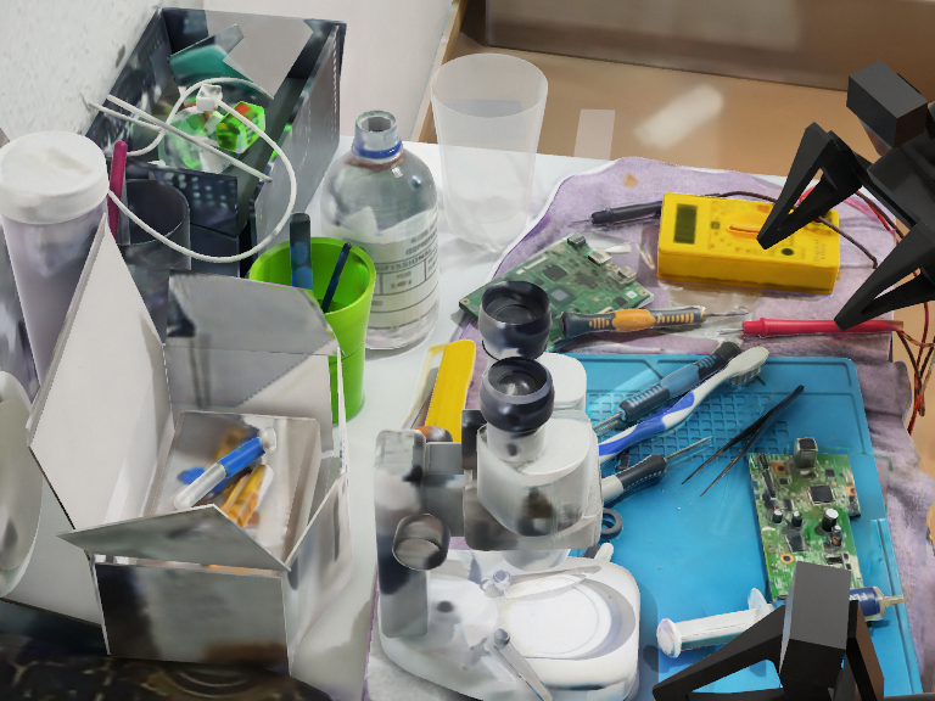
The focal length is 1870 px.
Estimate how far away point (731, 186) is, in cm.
139.2
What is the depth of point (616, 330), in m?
1.25
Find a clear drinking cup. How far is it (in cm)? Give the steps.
Pixel: (474, 121)
Opposite edges: (488, 53), (488, 244)
Span in pixels = 244 − 53 = 191 px
Real span ≈ 13.5 cm
Distance = focal length × real span / span in pixels = 1870 × 13.5 / 191 = 132.2 cm
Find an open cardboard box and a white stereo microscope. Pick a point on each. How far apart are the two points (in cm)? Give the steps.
Open cardboard box: at (246, 325), depth ≈ 111.8 cm
White stereo microscope: at (480, 633), depth ≈ 103.5 cm
Gap in the image plane ≈ 22.1 cm
Depth gap = 111.8 − 103.5 = 8.3 cm
Straight-line distance = √(gap in the image plane² + depth gap²) = √(22.1² + 8.3²) = 23.6 cm
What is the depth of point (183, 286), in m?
1.10
